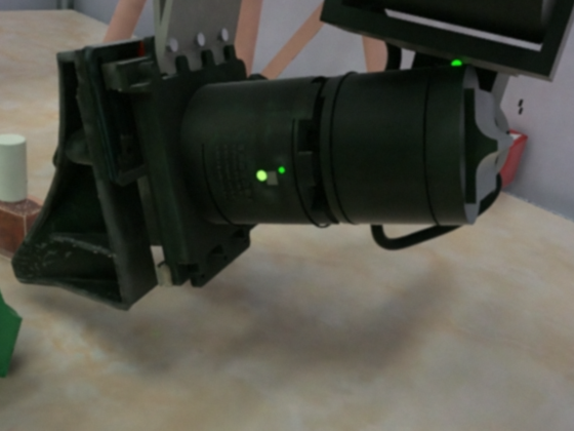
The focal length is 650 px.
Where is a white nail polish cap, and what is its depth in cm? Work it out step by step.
Location: (5, 189)
Edge pixels: (9, 134), (12, 201)
Apparent span = √((12 - 9)² + (201 - 134)²) = 67 px
True span ≈ 3.4 cm
Distance from the camera = focal length × true span / apparent span = 650 × 3.4 / 67 = 33.0 cm
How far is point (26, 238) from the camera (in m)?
0.294
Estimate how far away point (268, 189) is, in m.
0.240
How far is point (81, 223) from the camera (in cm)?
27.9
